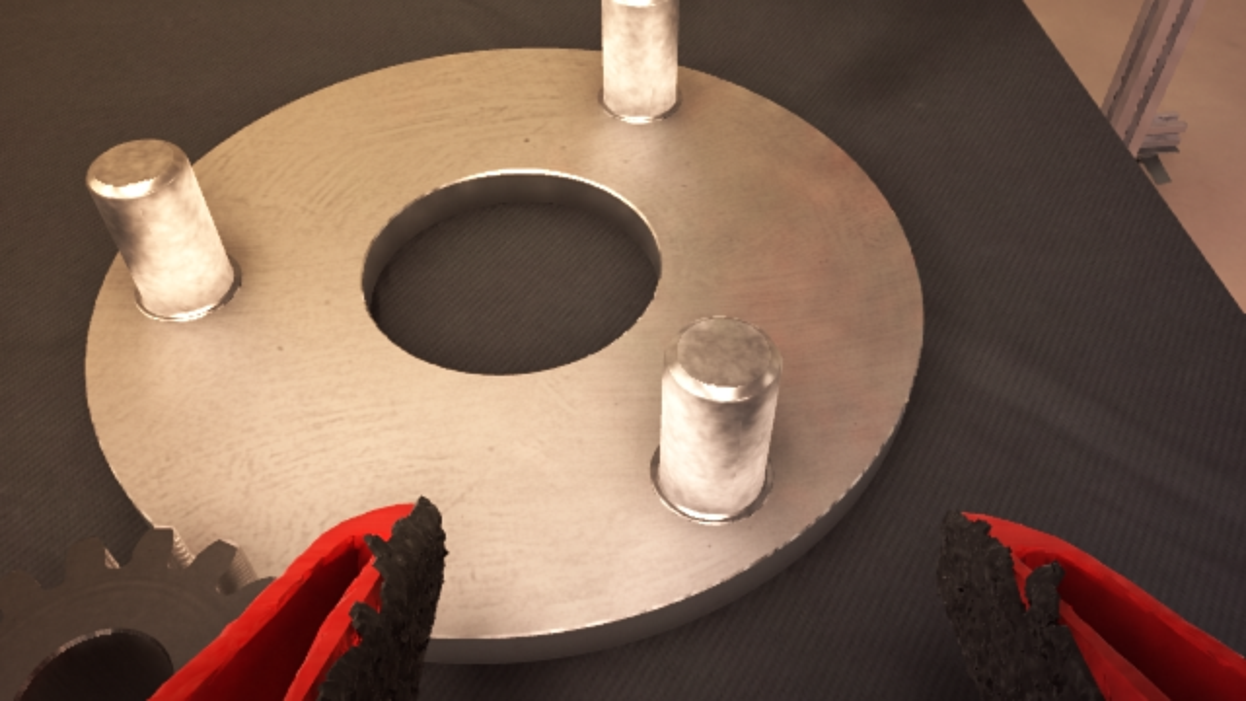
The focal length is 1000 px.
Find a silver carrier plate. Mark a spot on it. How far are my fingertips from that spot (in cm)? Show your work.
Where the fingertips would meet: pixel (691, 583), depth: about 10.1 cm
Silver carrier plate: pixel (783, 285), depth: about 16.6 cm
Forward = object depth - fingertip depth = 16.6 - 10.1 = 6.5 cm
Right of the fingertips: about 2.0 cm
Down from the fingertips: about -3.4 cm
Distance = sqrt(forward^2 + right^2 + down^2) = sqrt(6.5^2 + 2.0^2 + (-3.4)^2) = 7.6 cm
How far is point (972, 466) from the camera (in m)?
0.15
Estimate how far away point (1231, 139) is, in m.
1.74
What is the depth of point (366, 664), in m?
0.07
